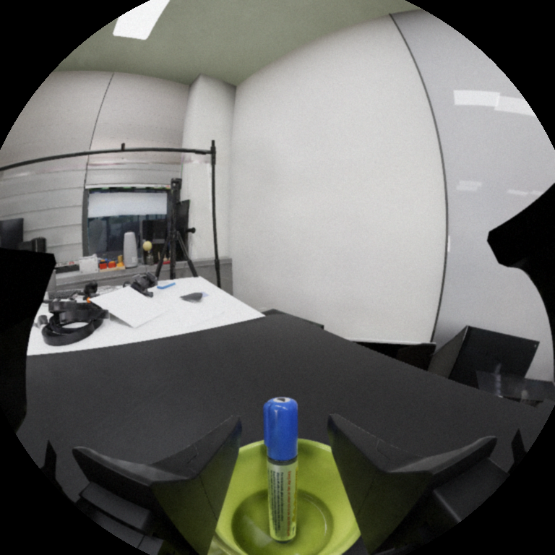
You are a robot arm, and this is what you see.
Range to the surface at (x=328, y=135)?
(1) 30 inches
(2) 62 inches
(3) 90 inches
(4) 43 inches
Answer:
(4) 43 inches
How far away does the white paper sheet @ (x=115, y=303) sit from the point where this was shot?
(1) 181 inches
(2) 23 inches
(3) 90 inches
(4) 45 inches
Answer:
(2) 23 inches
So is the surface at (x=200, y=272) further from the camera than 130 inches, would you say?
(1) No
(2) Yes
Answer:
(1) No
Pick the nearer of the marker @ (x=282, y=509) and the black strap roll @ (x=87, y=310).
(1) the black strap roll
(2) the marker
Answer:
(2) the marker
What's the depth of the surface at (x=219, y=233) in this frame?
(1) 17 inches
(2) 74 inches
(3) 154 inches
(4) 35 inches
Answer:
(2) 74 inches
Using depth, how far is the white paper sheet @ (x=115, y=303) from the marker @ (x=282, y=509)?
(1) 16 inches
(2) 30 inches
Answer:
(2) 30 inches
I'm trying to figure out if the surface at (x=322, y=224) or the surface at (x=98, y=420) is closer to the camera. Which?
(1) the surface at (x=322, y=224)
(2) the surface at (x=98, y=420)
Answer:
(2) the surface at (x=98, y=420)
